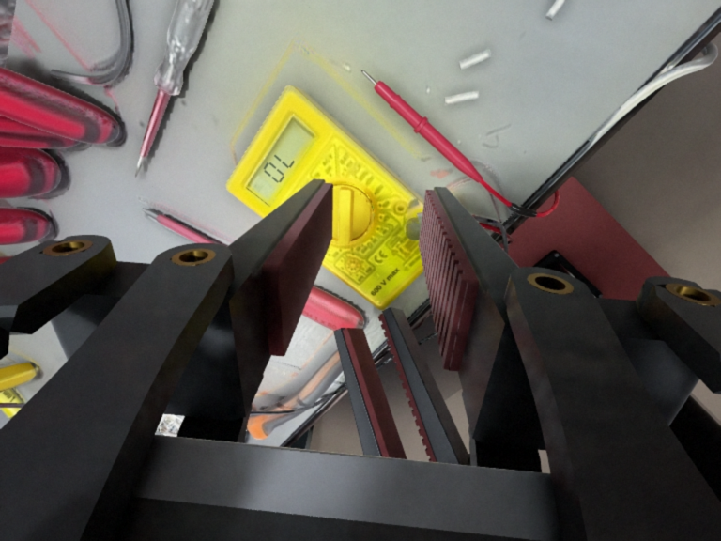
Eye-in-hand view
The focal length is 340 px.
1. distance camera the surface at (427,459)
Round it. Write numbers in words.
One hundred thirty-four centimetres.
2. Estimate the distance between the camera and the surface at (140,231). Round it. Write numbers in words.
Twenty-five centimetres.
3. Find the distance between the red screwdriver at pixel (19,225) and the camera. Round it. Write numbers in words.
Twenty-two centimetres.
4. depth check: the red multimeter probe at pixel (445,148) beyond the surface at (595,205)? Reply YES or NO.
NO.
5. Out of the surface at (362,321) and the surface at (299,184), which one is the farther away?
The surface at (362,321).
